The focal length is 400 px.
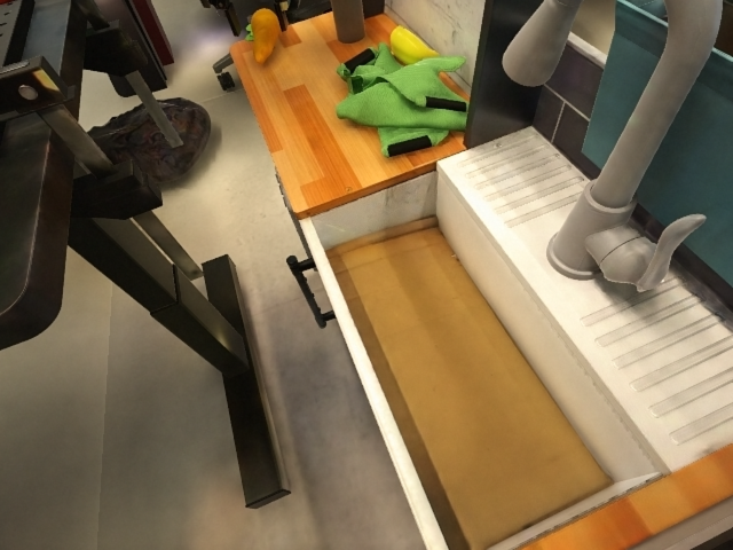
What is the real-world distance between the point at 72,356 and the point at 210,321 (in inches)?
21.95

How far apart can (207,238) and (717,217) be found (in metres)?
1.17

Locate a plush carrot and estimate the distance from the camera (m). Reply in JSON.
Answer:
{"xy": [266, 38], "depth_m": 0.570}

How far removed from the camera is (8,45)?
0.35m

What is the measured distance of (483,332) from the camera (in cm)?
41.4

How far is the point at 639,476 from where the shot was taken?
0.29 m

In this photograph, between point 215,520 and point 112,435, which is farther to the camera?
point 112,435

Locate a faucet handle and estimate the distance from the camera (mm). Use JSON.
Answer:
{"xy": [632, 261], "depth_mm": 267}

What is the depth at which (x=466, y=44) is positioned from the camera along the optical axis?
0.45 metres

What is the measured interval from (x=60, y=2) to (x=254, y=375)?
68.3cm

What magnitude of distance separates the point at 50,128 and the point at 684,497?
1.607 ft

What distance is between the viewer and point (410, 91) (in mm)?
428

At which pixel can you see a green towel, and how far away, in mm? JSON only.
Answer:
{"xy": [408, 115], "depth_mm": 440}

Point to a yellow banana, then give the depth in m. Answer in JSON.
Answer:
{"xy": [406, 50], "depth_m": 0.507}

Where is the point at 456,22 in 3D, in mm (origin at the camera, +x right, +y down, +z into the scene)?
(102, -287, 450)

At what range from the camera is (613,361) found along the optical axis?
0.29 meters

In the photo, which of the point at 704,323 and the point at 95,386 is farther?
the point at 95,386

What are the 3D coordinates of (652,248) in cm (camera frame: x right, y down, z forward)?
(19.3, -1.8, 26.7)

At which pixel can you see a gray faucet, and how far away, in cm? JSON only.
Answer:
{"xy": [656, 107], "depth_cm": 21.3}

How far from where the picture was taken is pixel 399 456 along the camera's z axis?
0.928ft

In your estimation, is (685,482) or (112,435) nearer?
(685,482)

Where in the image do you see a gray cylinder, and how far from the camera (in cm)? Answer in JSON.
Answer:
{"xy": [344, 20], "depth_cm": 55.1}

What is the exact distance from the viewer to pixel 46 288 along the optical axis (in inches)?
8.89
